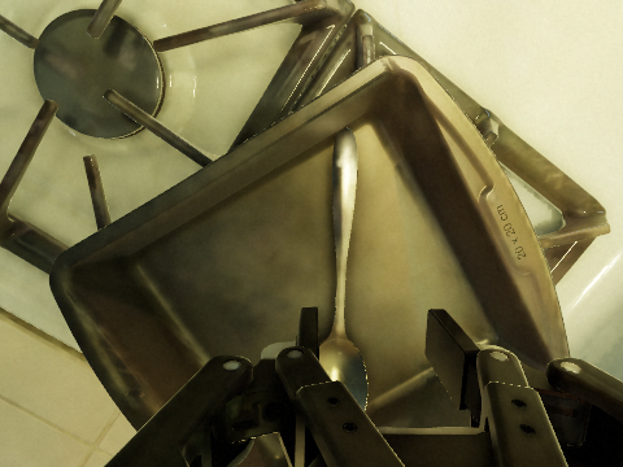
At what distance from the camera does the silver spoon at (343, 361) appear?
26.0 cm
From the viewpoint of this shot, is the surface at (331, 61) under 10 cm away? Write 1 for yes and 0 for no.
0
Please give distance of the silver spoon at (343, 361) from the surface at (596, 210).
20.3 cm
